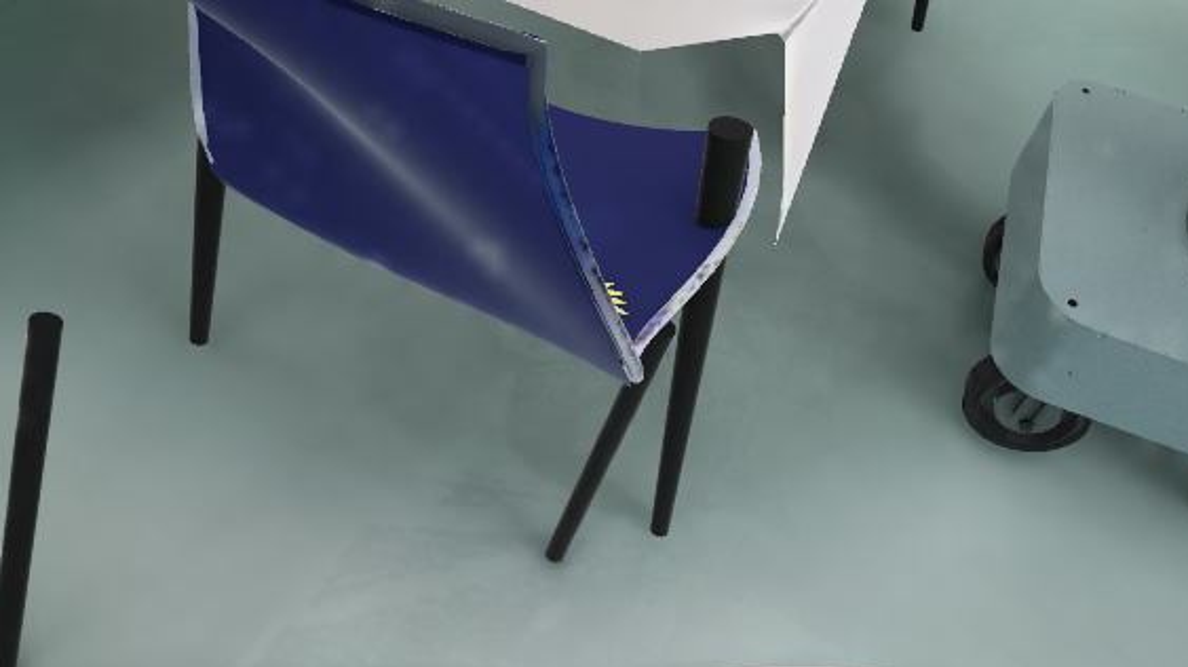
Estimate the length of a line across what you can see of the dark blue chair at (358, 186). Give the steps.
Real size ≈ 46.1 cm
Endpoints: (192, 96), (666, 353)
Size in pixels = √((666 − 192)² + (353 − 96)²) = 539 px
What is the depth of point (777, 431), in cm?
153.5
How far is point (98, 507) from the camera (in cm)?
128.2
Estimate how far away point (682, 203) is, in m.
1.102
